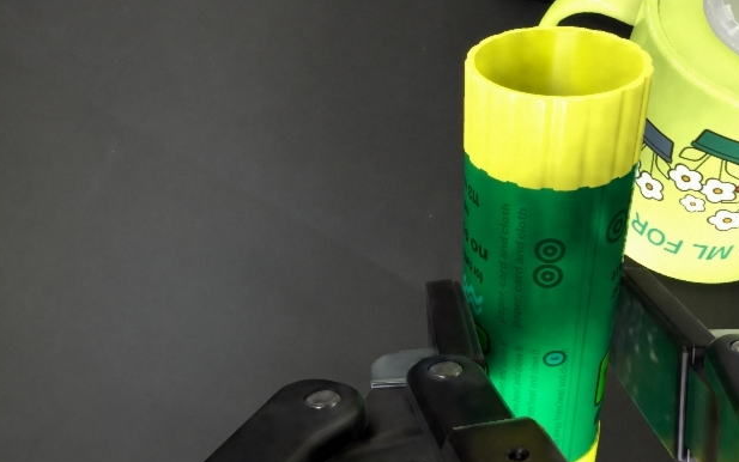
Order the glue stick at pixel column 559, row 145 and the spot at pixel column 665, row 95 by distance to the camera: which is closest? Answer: glue stick at pixel column 559, row 145
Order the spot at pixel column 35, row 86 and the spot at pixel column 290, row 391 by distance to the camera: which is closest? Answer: spot at pixel column 290, row 391
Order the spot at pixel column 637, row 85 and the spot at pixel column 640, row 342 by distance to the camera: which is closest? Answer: spot at pixel column 637, row 85
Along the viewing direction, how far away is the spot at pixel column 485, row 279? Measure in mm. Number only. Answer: 149
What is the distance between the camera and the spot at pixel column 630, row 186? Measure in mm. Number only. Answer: 138
